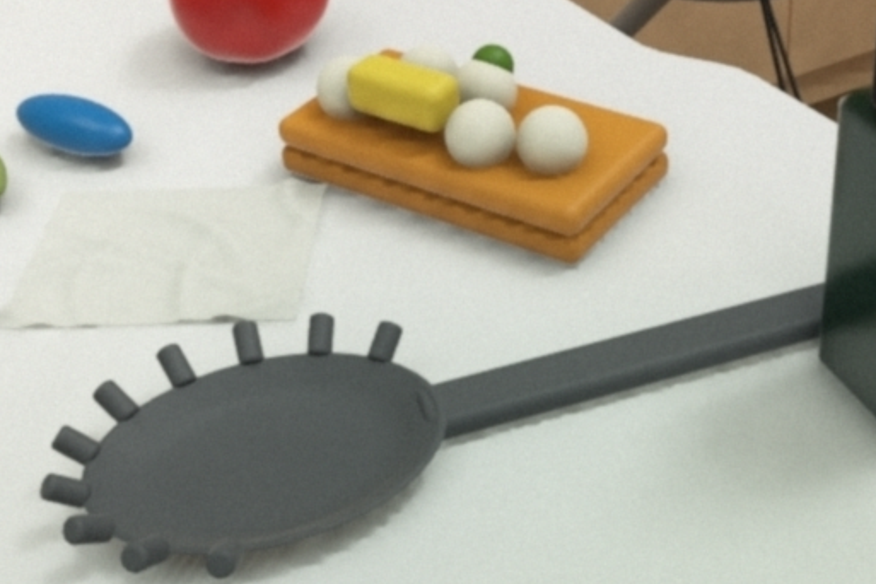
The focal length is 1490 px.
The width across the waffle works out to 8.5 cm.
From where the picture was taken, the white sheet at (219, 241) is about 64.1 cm away.
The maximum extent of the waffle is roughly 15.6 cm.
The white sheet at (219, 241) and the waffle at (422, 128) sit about 10.0 cm from each other.
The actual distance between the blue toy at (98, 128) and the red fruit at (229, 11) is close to 9.3 cm.
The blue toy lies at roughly 68.7 cm from the camera.
